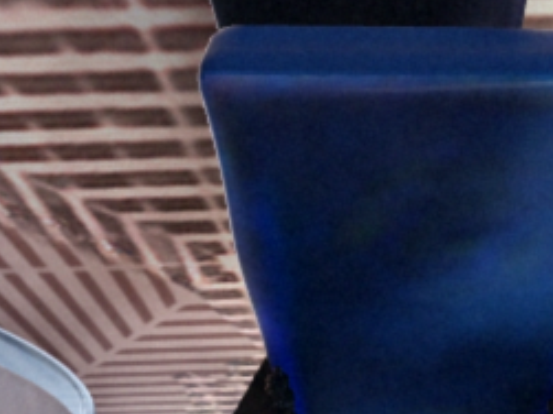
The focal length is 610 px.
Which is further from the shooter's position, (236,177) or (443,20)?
(443,20)

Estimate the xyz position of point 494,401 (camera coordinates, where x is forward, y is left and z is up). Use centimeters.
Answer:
(11.1, -4.0, -3.6)

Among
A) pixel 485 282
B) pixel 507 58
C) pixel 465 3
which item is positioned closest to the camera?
pixel 507 58

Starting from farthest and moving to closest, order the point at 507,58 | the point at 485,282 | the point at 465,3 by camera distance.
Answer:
1. the point at 465,3
2. the point at 485,282
3. the point at 507,58

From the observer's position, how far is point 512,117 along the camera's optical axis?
0.064 m

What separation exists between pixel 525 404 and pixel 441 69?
76 millimetres

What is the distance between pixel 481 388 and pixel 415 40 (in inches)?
2.74

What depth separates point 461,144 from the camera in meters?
0.068

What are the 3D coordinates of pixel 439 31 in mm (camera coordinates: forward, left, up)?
(67, -19, 20)

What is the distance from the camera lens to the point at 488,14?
117 mm

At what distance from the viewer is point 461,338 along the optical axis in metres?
0.097

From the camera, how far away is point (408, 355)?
102mm

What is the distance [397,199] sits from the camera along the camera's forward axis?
0.076 m

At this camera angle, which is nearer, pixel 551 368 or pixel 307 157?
pixel 307 157

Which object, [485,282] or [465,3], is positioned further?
[465,3]

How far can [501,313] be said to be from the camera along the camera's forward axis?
91mm

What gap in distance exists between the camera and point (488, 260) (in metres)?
0.082

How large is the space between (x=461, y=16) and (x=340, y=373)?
73mm

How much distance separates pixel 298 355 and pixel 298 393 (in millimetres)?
13

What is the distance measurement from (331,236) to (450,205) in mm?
17

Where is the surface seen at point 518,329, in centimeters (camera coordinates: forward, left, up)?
(9.3, -3.8, -2.0)

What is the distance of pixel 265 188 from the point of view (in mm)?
77
